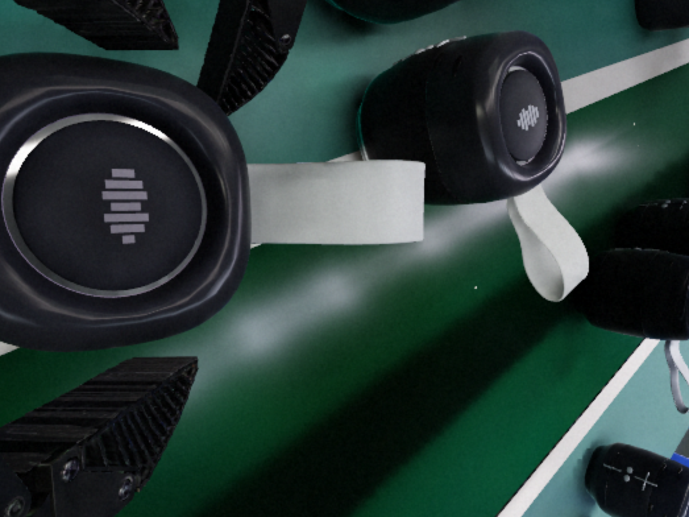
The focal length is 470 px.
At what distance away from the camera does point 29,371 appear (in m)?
0.281

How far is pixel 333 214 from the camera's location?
20.6 cm

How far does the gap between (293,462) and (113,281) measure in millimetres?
274

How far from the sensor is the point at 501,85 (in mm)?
290

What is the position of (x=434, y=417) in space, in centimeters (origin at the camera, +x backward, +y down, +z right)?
(-49.6, 17.0, 9.6)

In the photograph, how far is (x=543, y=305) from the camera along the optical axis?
0.611 metres

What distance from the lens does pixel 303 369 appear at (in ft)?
1.288

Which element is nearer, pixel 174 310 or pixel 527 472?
pixel 174 310

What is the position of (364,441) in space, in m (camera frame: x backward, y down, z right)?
(-0.439, 0.171, 0.019)

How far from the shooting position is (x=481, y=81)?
28.4 cm

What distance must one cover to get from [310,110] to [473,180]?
0.474 feet

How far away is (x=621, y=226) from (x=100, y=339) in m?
0.755

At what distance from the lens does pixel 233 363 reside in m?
0.355

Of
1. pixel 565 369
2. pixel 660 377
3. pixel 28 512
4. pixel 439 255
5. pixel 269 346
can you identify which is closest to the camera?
pixel 28 512

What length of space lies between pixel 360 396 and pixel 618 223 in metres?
0.541

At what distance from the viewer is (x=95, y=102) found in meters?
0.164
